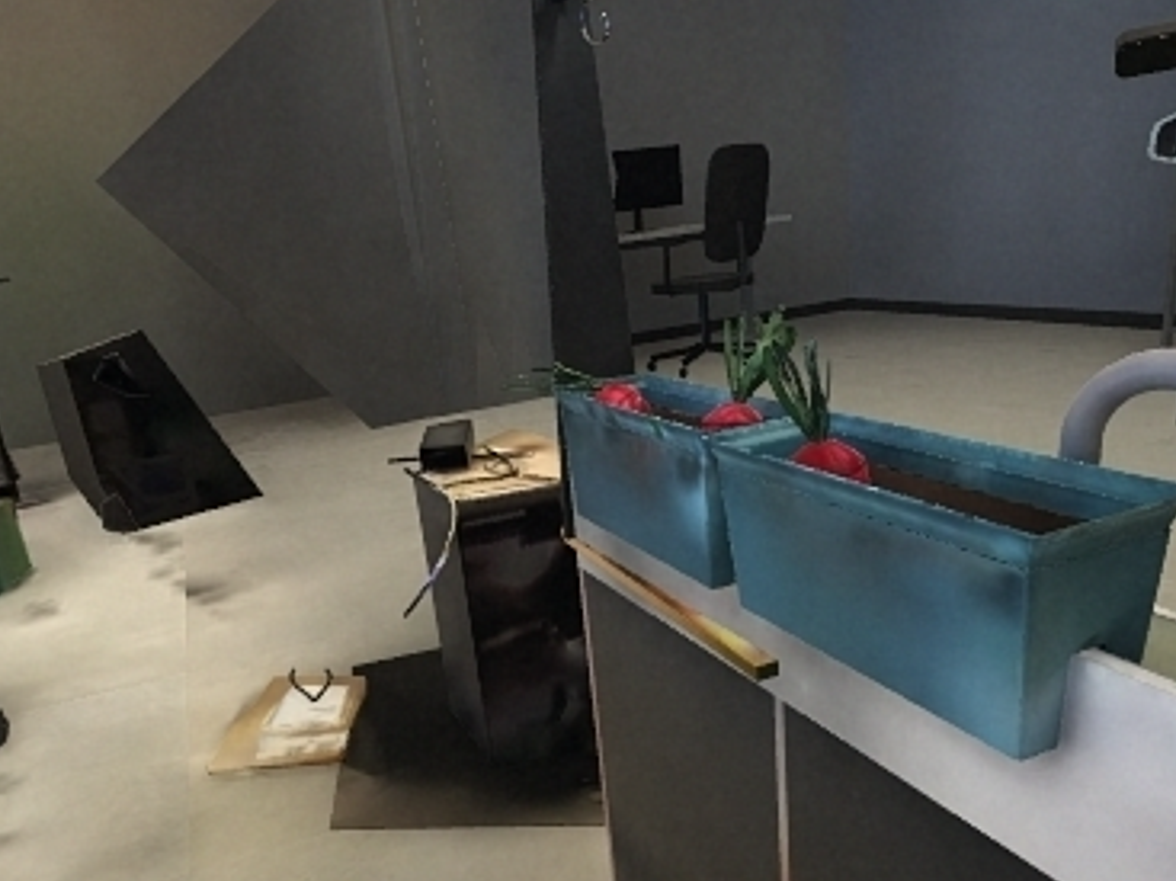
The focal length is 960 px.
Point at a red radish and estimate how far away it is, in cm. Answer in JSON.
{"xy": [815, 424], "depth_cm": 57.2}
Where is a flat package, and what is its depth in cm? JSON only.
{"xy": [286, 716], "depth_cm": 191.1}
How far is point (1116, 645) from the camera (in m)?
0.448
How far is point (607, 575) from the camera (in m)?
0.932
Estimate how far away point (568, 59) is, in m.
0.857
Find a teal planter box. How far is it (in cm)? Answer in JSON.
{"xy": [956, 536], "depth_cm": 44.2}
